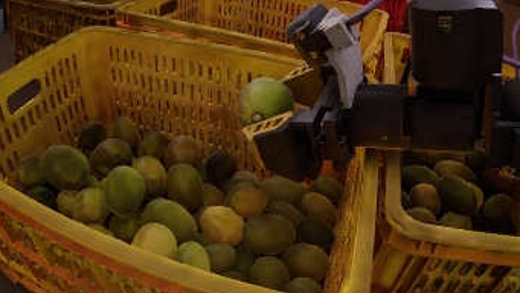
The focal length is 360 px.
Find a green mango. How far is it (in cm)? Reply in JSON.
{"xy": [255, 95], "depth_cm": 32.6}
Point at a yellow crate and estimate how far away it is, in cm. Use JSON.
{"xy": [112, 283], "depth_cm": 25.1}
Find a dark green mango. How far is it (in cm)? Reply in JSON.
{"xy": [446, 188], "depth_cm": 56.3}
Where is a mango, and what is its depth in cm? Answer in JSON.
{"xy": [31, 167], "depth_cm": 39.0}
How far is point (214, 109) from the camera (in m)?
0.550
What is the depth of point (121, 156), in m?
0.491
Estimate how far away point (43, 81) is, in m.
0.432
